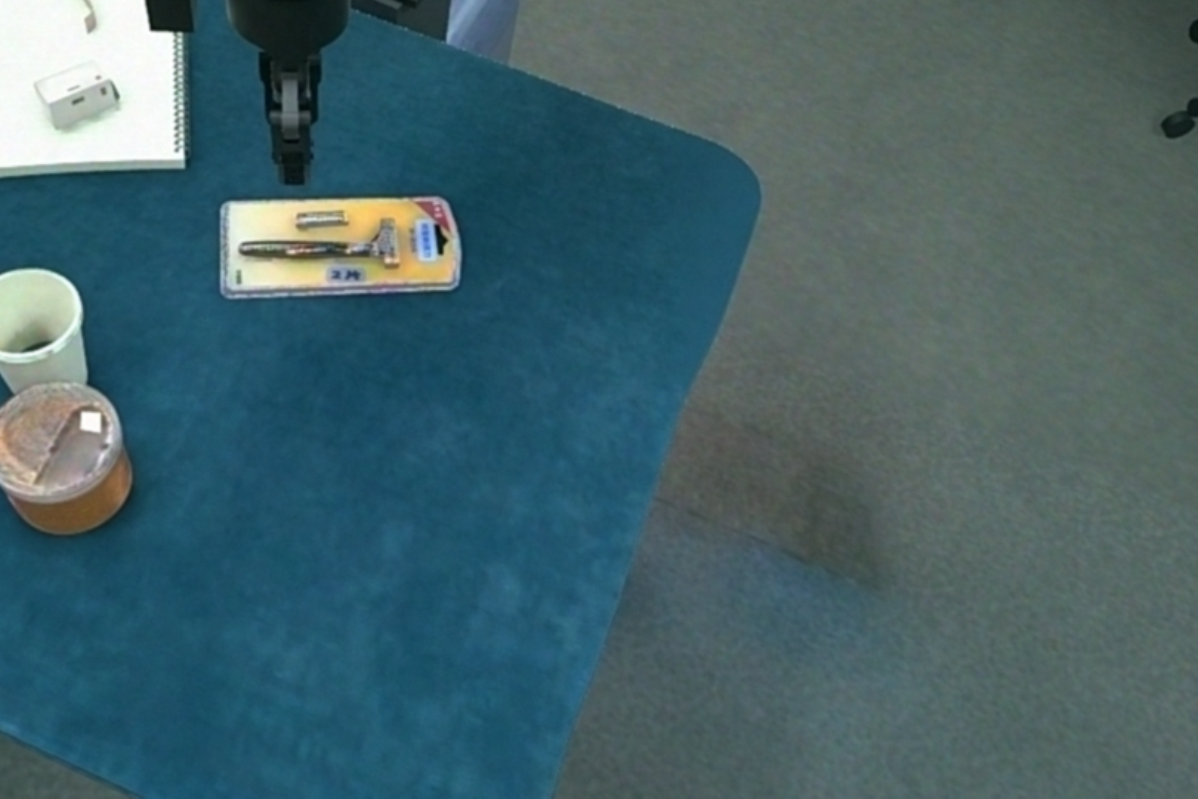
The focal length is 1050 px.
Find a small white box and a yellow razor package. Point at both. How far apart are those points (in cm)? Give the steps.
Small white box: at (83, 99), depth ~ 89.1 cm
Yellow razor package: at (395, 261), depth ~ 85.5 cm
Gap across the image ~ 30.1 cm
Depth gap = 89.1 - 85.5 = 3.6 cm
Total distance = sqrt(gap across the image**2 + depth gap**2) = sqrt(30.1**2 + 3.6**2) = 30.3 cm
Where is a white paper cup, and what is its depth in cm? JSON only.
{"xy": [15, 335], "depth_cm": 76.4}
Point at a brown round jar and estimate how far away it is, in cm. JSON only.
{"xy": [110, 496], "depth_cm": 70.7}
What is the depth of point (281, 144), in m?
0.66
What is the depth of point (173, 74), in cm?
94.8
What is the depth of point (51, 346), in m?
0.70
